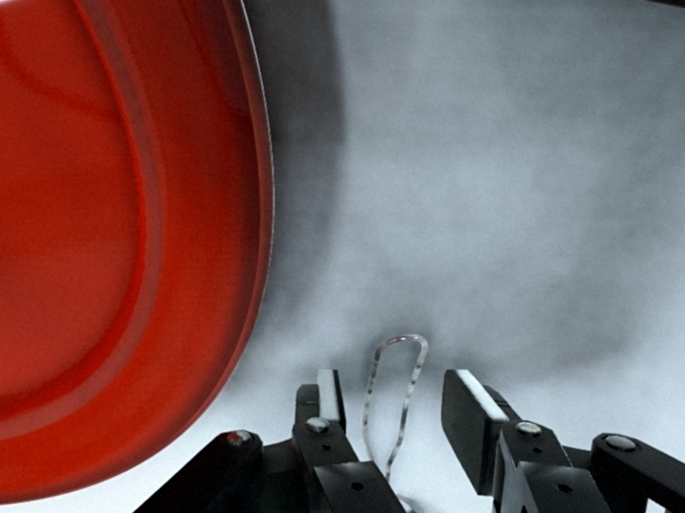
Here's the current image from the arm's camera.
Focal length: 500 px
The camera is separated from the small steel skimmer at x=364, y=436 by 0.186 m.
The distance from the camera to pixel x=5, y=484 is 0.162 m.
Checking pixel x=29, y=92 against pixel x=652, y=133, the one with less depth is pixel x=29, y=92.
